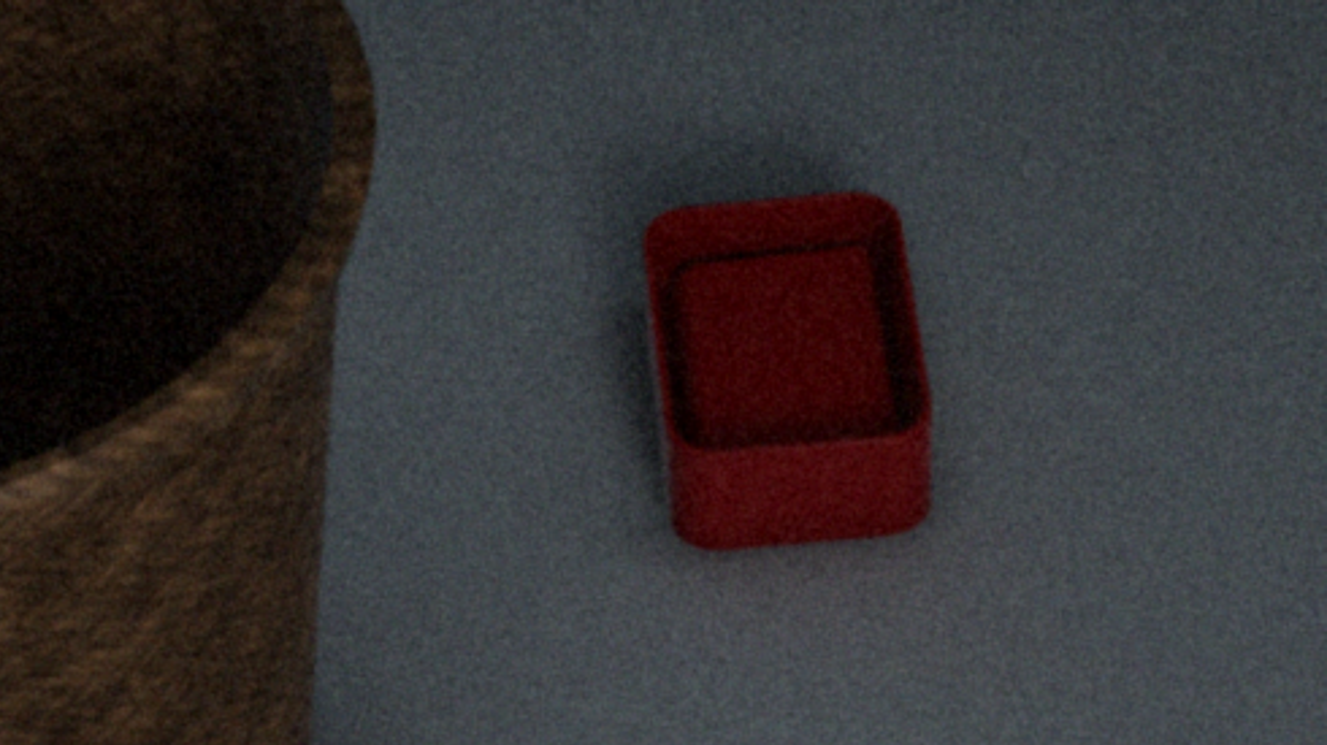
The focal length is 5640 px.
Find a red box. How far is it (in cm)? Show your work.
Pixel: (746, 442)
Opposite edges: (652, 383), (923, 358)
Apparent span = sqrt((923 - 652)**2 + (383 - 358)**2) = 272 px
Physical span ~ 7.7 cm
Distance from the camera = focal length * physical span / apparent span = 5640 * 7.7 / 272 = 159.7 cm
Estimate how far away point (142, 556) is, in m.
1.33
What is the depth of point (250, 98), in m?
1.43
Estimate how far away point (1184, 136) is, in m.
1.70
